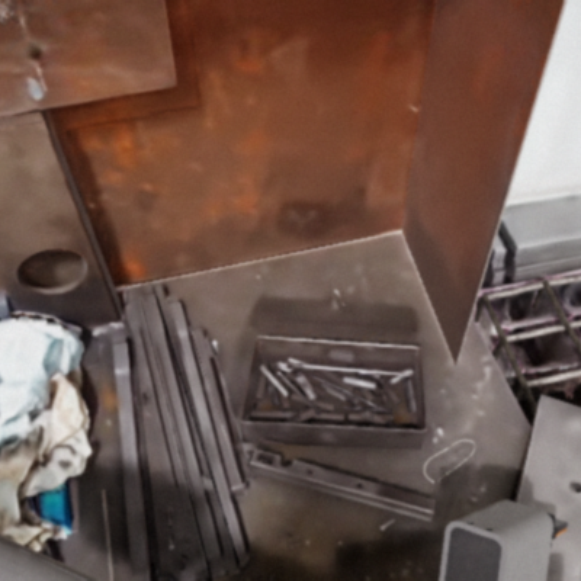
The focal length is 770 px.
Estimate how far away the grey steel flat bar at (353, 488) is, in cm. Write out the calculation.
Real size ≈ 17.8 cm
Edges: (251, 460), (434, 510)
Size in the image = √((434 − 251)² + (510 − 460)²) = 190 px
Depth = focal length × real size ÷ size in the image = 770 × 17.8 ÷ 190 = 72.1 cm
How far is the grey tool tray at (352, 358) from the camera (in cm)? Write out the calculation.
Real size ≈ 17.9 cm
Edges: (247, 389), (424, 400)
Size in the image = √((424 − 247)² + (400 − 389)²) = 177 px
Depth = focal length × real size ÷ size in the image = 770 × 17.9 ÷ 177 = 77.9 cm
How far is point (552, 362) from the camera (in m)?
1.047
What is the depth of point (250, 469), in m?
0.760
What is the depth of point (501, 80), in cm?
58.0
